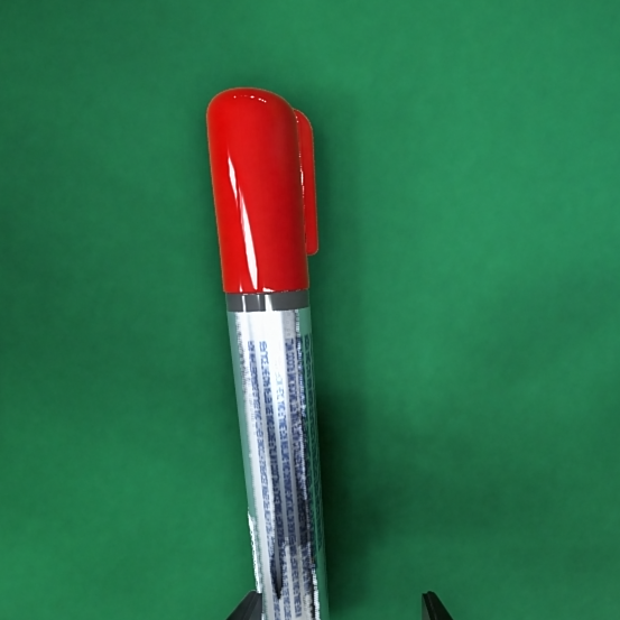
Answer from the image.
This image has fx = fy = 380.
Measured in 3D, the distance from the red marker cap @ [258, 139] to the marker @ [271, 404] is 48 mm.
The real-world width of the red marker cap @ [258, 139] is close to 20 mm.
